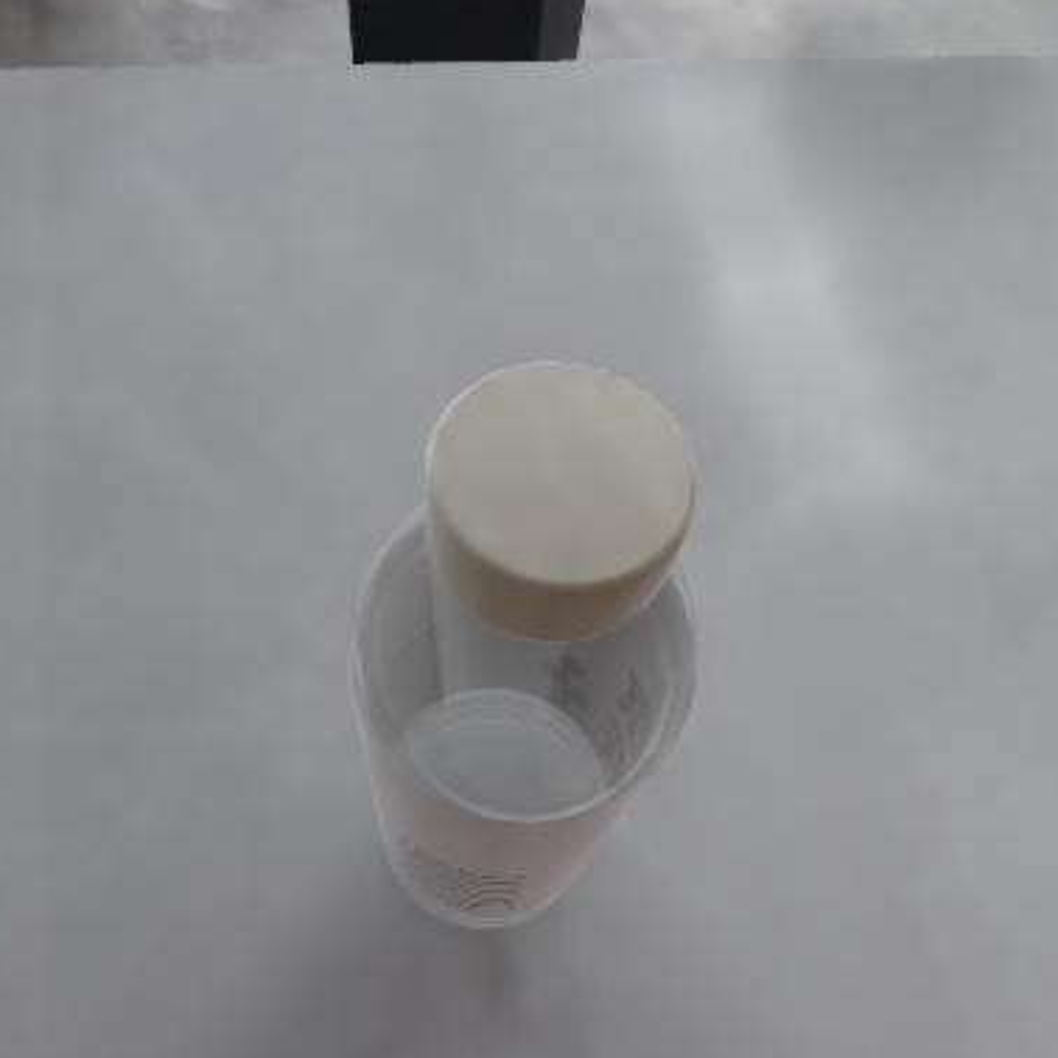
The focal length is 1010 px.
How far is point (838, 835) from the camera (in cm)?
36.1
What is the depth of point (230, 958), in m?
0.316
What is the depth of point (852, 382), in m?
0.452
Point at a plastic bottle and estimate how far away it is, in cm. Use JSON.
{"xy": [499, 801], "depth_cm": 17.8}
